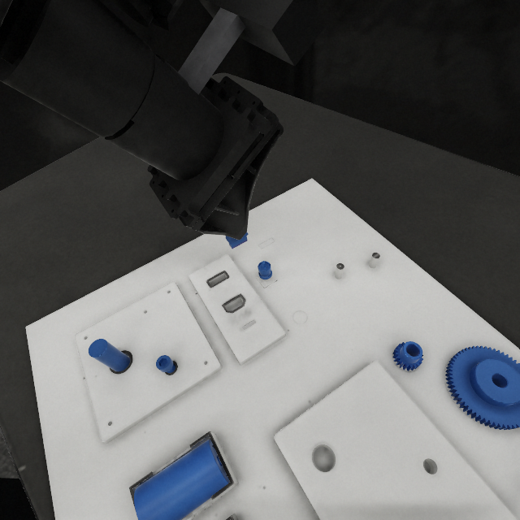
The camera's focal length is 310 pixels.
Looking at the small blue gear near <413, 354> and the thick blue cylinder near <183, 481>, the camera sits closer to the thick blue cylinder.
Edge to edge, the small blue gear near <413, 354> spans 2.3 centimeters.
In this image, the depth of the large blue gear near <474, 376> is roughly 24.4 centimeters.
